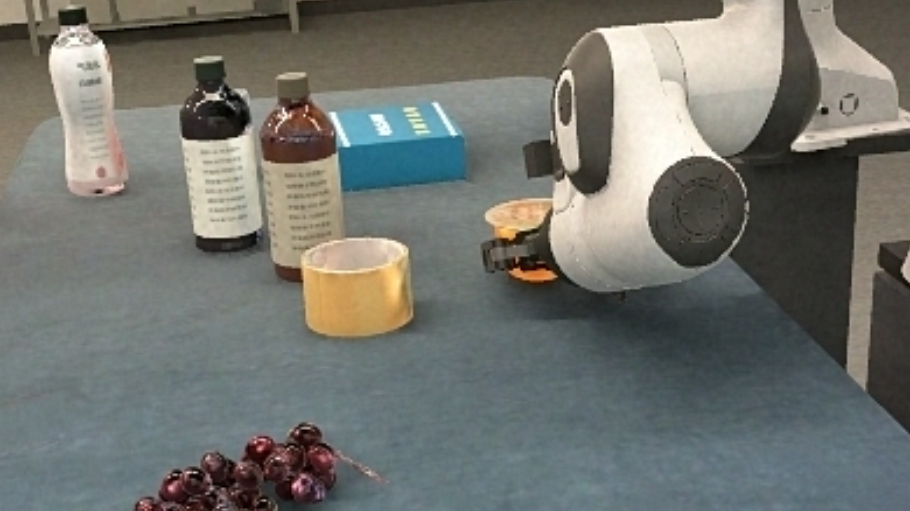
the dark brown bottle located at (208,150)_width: 0.06 meters.
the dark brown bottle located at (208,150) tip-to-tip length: 0.16 meters.
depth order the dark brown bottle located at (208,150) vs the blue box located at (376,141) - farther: The blue box.
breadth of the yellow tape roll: 0.09 meters.
